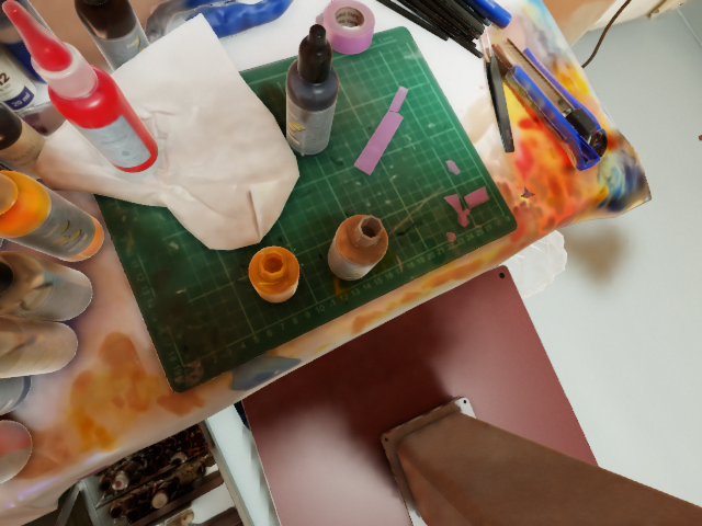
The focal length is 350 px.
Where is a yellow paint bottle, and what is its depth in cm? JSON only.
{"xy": [60, 235], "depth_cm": 20.7}
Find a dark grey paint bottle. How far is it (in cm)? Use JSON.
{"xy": [307, 102], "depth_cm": 22.1}
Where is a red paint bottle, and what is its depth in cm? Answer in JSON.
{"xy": [112, 112], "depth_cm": 20.3}
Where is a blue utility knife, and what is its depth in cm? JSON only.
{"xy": [525, 80], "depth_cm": 32.3}
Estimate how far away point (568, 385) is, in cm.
103.7
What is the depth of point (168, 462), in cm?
79.9
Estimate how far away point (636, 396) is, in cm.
106.5
